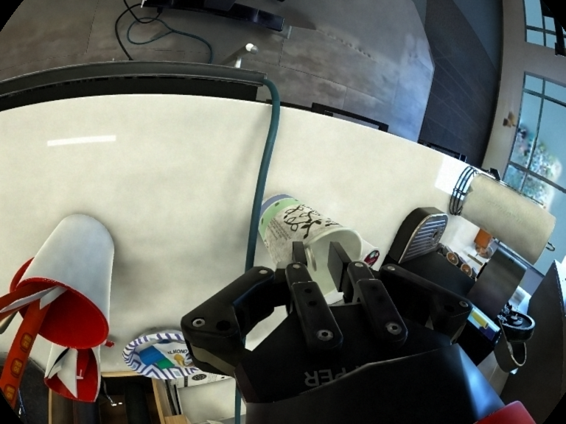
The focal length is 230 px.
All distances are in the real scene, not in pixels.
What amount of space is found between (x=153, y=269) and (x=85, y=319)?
11.0 cm

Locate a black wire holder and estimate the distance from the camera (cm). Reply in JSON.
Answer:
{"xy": [461, 193], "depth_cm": 51.3}

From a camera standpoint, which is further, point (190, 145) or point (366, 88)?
point (366, 88)

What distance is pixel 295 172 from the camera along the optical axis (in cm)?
28.1

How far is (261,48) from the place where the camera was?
904 millimetres

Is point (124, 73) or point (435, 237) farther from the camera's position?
point (435, 237)

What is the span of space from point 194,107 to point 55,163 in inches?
6.23

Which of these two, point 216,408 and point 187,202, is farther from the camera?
point 216,408

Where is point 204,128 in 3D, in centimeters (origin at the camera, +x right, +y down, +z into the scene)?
(-7.8, -8.3, 20.9)

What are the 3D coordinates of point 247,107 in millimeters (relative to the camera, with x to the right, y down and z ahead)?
(-37, -107, 218)

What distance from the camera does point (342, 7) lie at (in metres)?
0.93

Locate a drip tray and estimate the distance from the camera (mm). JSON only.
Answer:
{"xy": [415, 221], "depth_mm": 435}

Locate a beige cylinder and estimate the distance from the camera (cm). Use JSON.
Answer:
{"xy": [483, 205], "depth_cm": 45.8}

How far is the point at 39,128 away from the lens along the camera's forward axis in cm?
12.2

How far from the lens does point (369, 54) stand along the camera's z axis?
1148 mm

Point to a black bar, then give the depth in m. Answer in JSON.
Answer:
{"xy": [323, 108], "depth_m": 0.381}

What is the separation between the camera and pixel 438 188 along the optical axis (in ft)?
1.58

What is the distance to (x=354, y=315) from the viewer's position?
0.09 meters

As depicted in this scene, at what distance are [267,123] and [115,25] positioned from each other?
998mm

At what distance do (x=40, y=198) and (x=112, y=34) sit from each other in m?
0.97

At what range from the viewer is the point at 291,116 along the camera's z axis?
0.801 feet
